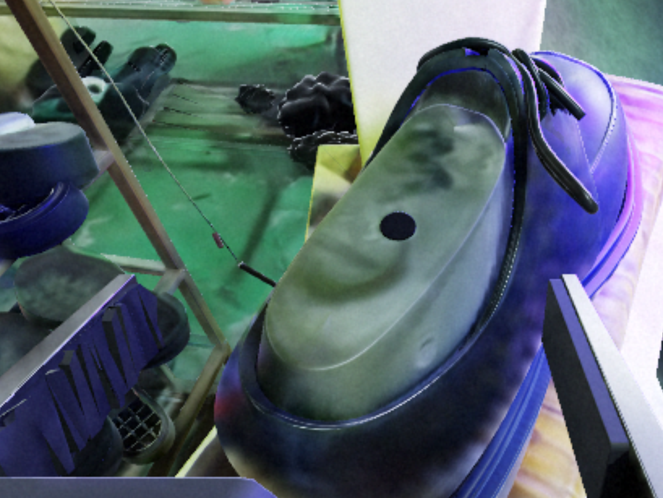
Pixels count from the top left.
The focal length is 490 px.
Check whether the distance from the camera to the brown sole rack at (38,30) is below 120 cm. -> yes
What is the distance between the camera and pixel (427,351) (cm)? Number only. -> 12.1
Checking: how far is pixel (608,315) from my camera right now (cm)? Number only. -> 21.2
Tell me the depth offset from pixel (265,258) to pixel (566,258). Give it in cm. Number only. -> -126.7
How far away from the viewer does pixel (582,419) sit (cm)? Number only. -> 8.4
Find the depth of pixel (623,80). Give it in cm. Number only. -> 29.8
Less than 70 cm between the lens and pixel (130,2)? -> no
